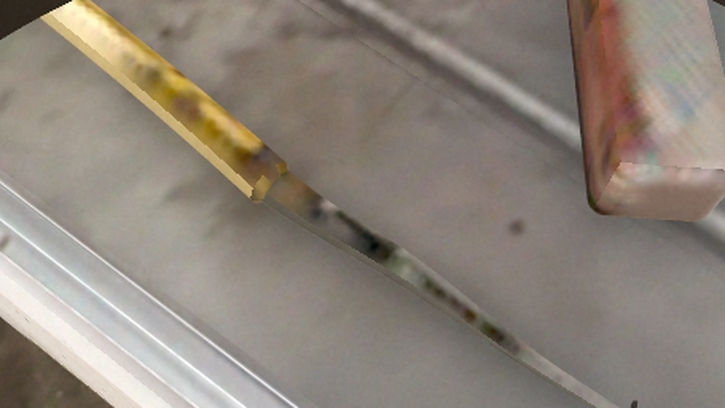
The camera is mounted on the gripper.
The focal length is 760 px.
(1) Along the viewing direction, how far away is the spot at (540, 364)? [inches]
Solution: The z-distance from the camera to the spot at (540, 364) is 6.9 in.
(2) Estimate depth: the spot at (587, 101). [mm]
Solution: The range from the camera to the spot at (587, 101) is 207 mm.
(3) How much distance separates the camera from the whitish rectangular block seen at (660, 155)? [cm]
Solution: Seen from the camera, the whitish rectangular block seen at (660, 155) lies at a depth of 18.0 cm.
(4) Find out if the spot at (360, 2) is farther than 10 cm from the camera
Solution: Yes.
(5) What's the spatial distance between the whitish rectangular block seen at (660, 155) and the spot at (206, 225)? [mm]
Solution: A straight line from the whitish rectangular block seen at (660, 155) to the spot at (206, 225) would be 115 mm long.
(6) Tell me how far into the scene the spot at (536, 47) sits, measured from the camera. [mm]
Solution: Seen from the camera, the spot at (536, 47) lies at a depth of 234 mm.
